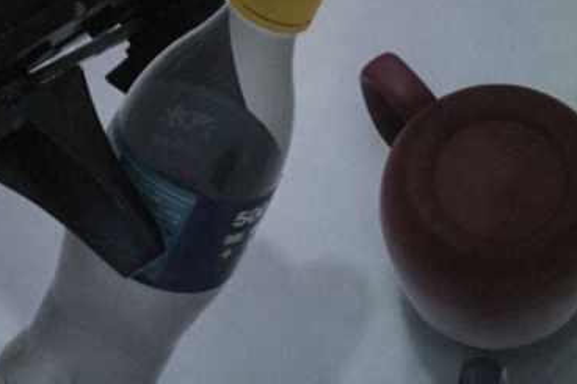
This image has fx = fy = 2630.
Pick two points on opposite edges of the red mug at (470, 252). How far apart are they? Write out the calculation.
Actual size ≈ 10.8 cm
Edges: (470, 86), (470, 344)
Size in the image = 344 - 86 = 258 px
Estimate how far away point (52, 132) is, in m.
0.892
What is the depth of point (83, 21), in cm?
95.8
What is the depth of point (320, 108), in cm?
112.9
